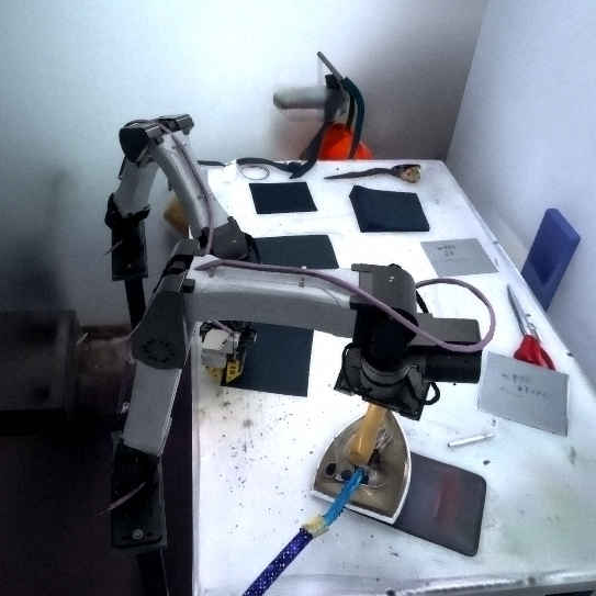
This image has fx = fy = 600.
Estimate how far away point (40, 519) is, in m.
1.71
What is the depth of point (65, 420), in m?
1.89
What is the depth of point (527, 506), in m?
0.94
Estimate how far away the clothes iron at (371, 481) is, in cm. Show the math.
Actual size ~ 14.2 cm
Edge pixels: (318, 463), (407, 493)
Apparent size = sqrt((407 - 318)**2 + (493 - 463)**2) = 94 px
Depth = focal length * actual size / apparent size = 600 * 14.2 / 94 = 90.6 cm
